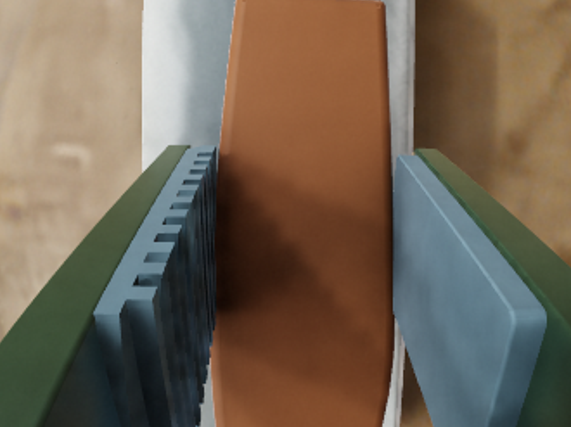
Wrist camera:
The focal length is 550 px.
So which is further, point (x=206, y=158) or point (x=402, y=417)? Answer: Point (x=402, y=417)
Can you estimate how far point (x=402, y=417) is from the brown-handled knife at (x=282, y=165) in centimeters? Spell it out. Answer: Eleven centimetres
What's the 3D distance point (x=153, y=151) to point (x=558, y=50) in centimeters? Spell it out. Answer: Twelve centimetres
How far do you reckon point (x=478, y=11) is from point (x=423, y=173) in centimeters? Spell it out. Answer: Ten centimetres
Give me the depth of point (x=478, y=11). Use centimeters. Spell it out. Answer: Fourteen centimetres
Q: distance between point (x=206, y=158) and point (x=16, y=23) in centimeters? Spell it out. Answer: Eleven centimetres
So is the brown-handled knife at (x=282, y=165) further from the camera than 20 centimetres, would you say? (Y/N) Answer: N
